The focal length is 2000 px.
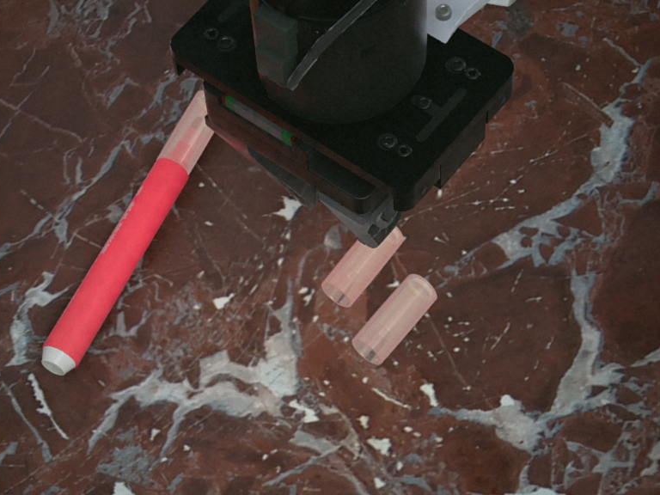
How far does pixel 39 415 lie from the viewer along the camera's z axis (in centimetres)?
75.7

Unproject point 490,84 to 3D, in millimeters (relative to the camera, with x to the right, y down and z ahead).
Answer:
(53, -54, 662)

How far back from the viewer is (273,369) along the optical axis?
30.07 inches

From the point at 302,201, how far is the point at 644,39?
0.182 metres

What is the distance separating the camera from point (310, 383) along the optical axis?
0.760 m

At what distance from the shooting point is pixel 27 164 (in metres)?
0.816

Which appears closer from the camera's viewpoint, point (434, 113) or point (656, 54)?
point (434, 113)

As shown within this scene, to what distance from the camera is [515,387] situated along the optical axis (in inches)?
29.78

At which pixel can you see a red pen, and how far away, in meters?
(103, 298), 0.767 meters

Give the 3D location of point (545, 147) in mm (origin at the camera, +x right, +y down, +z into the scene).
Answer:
(87, -41, 811)

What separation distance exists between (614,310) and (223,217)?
0.159 metres

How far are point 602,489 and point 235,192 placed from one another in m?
0.191

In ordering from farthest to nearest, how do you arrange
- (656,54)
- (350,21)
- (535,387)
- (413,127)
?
(656,54)
(535,387)
(413,127)
(350,21)

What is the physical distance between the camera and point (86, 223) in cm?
80.0

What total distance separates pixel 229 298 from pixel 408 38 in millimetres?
180

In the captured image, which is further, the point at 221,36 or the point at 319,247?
the point at 319,247

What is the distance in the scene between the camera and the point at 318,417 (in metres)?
0.753

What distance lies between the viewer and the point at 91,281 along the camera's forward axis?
0.769 metres

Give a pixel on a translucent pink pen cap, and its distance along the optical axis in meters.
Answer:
(351,271), 0.768 meters
